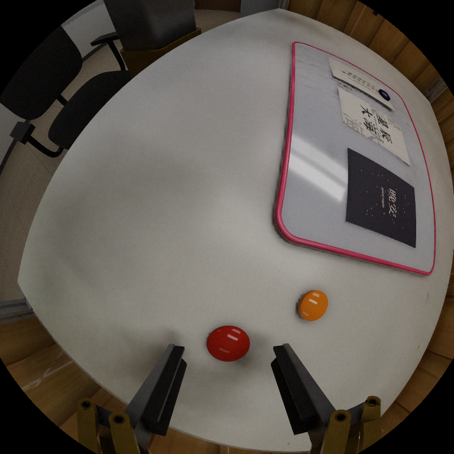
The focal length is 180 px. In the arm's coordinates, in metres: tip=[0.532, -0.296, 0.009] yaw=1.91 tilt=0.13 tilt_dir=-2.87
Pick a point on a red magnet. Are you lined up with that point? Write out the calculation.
Red magnet: pixel (229, 338)
Going straight down, the gripper lands at: (228, 343)
Offset right in the image ≈ 0.000 m
Offset up in the image ≈ 0.004 m
Image right, in the arm's axes = (cos(yaw), sin(yaw)) = (cos(1.91), sin(1.91)) = (-0.333, 0.943)
Image up, in the arm's axes = (-sin(yaw), cos(yaw)) = (-0.943, -0.333)
Move = offset right · image right + offset up · image up = 0.000 · (-0.333, 0.943) + 0.004 · (-0.943, -0.333) = (-0.004, -0.001) m
New position = tip + move = (0.532, -0.296) + (-0.004, -0.001) = (0.528, -0.297) m
Distance to move = √((-0.004)² + (-0.001)²) = 0.004 m
Lined up (within 0.02 m)? 0.004 < 0.02, so yes
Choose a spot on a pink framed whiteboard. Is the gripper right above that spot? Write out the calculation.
Pink framed whiteboard: pixel (306, 224)
Going straight down, the gripper lands at: (228, 343)
Offset right in the image ≈ 0.070 m
Offset up in the image ≈ 0.103 m
Image right, in the arm's axes = (cos(yaw), sin(yaw)) = (cos(1.91), sin(1.91)) = (-0.333, 0.943)
Image up, in the arm's axes = (-sin(yaw), cos(yaw)) = (-0.943, -0.333)
Move = offset right · image right + offset up · image up = 0.070 · (-0.333, 0.943) + 0.103 · (-0.943, -0.333) = (-0.120, 0.032) m
New position = tip + move = (0.532, -0.296) + (-0.120, 0.032) = (0.412, -0.264) m
Distance to move = √((-0.120)² + 0.032²) = 0.124 m
Lined up (within 0.02 m)? 0.124 ≥ 0.02, so no
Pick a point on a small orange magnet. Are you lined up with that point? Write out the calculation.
Small orange magnet: pixel (309, 302)
Going straight down, the gripper lands at: (228, 343)
Offset right in the image ≈ 0.071 m
Offset up in the image ≈ 0.033 m
Image right, in the arm's axes = (cos(yaw), sin(yaw)) = (cos(1.91), sin(1.91)) = (-0.333, 0.943)
Image up, in the arm's axes = (-sin(yaw), cos(yaw)) = (-0.943, -0.333)
Move = offset right · image right + offset up · image up = 0.071 · (-0.333, 0.943) + 0.033 · (-0.943, -0.333) = (-0.055, 0.056) m
New position = tip + move = (0.532, -0.296) + (-0.055, 0.056) = (0.477, -0.240) m
Distance to move = √((-0.055)² + 0.056²) = 0.078 m
Lined up (within 0.02 m)? 0.078 ≥ 0.02, so no
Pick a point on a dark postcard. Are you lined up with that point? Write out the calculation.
Dark postcard: pixel (366, 183)
Going straight down, the gripper lands at: (228, 343)
Offset right in the image ≈ 0.159 m
Offset up in the image ≈ 0.152 m
Image right, in the arm's axes = (cos(yaw), sin(yaw)) = (cos(1.91), sin(1.91)) = (-0.333, 0.943)
Image up, in the arm's axes = (-sin(yaw), cos(yaw)) = (-0.943, -0.333)
Move = offset right · image right + offset up · image up = 0.159 · (-0.333, 0.943) + 0.152 · (-0.943, -0.333) = (-0.196, 0.099) m
New position = tip + move = (0.532, -0.296) + (-0.196, 0.099) = (0.336, -0.197) m
Distance to move = √((-0.196)² + 0.099²) = 0.220 m
Lined up (within 0.02 m)? 0.220 ≥ 0.02, so no
